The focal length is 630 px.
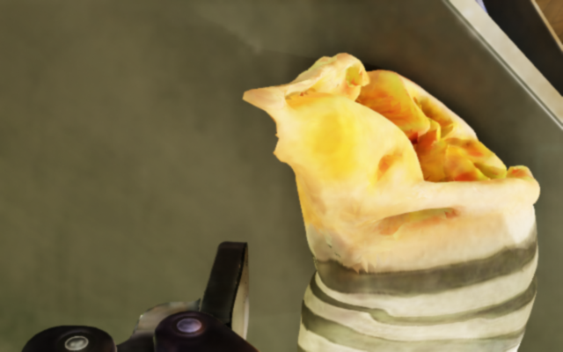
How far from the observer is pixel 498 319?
140mm

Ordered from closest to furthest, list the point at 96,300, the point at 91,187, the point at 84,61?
1. the point at 84,61
2. the point at 91,187
3. the point at 96,300

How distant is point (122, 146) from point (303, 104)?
0.273 feet

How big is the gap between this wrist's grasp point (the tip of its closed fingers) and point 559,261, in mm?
51

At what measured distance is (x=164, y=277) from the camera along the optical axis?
0.684 feet

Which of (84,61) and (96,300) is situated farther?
(96,300)

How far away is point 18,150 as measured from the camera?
18.5 centimetres

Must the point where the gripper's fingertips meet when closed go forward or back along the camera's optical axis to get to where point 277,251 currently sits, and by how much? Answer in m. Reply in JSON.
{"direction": "forward", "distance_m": 0.029}

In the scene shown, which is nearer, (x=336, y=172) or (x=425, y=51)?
(x=336, y=172)

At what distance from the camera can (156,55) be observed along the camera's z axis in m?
0.163

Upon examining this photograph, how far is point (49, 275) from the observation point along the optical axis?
0.702ft

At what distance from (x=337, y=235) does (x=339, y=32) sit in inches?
2.21

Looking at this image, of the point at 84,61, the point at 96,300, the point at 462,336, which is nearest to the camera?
the point at 462,336

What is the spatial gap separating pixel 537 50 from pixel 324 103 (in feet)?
0.942

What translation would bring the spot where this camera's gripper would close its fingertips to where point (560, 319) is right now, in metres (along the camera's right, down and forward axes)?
(0.053, 0.023, 0.032)

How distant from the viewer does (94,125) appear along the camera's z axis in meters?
0.177

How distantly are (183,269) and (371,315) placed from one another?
3.46 inches

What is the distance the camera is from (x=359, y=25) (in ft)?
0.499

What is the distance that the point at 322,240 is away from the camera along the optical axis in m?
0.128

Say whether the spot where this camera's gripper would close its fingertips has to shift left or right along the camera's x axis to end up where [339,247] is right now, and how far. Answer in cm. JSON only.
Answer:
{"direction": "left", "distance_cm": 2.4}

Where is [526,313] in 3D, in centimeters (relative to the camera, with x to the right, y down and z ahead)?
(5.6, 3.2, 14.5)

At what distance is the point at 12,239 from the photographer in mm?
206

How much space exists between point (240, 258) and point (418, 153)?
0.160ft

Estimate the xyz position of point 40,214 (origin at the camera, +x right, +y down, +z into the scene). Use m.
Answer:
(-0.076, 0.012, 0.199)

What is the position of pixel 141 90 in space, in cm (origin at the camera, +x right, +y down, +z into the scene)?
(-3.8, -2.3, 16.9)

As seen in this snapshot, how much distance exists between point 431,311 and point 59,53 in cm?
11.3

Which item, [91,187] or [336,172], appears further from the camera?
[91,187]
